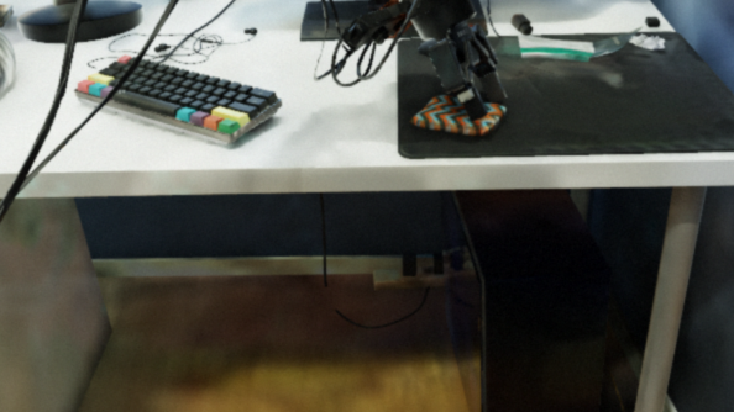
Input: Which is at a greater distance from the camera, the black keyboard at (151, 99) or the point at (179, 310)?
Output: point at (179, 310)
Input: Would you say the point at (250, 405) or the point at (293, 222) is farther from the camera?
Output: point at (293, 222)
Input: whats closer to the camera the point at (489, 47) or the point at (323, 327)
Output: point at (489, 47)
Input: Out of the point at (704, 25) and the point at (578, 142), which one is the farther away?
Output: point at (704, 25)
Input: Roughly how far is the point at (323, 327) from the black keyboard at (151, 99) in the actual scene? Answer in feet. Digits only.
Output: 2.9
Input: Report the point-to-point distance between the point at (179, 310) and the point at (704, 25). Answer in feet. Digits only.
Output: 4.2
